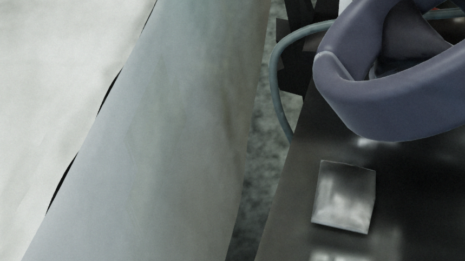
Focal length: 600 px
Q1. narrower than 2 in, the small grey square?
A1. Yes.

